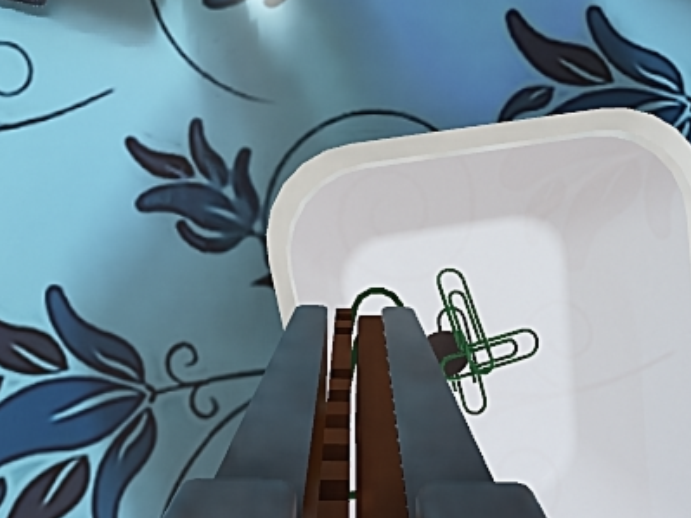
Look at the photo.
The z-distance from the camera to the point at (684, 170) is 0.10 meters.
Out of the point at (425, 427) and the point at (284, 226), closest to the camera is the point at (425, 427).
The difference in camera distance, the point at (478, 149) minus the point at (385, 447), is 0.06 meters.
In camera coordinates, the point at (338, 343) has a depth of 0.06 meters.
The estimated depth of the point at (393, 482) from the camera is 0.04 meters.
In the real scene, the point at (425, 427) and the point at (478, 149) are separated by 0.07 meters, point to point.
